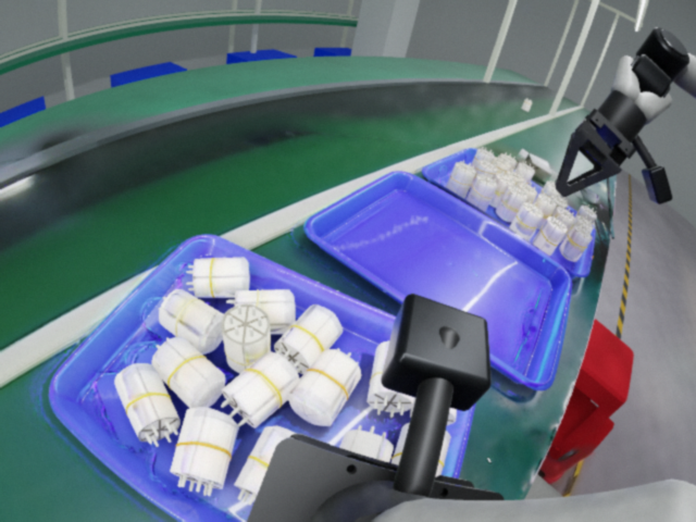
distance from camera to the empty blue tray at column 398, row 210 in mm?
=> 515
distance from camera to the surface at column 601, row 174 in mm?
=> 294
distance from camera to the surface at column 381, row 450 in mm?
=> 224
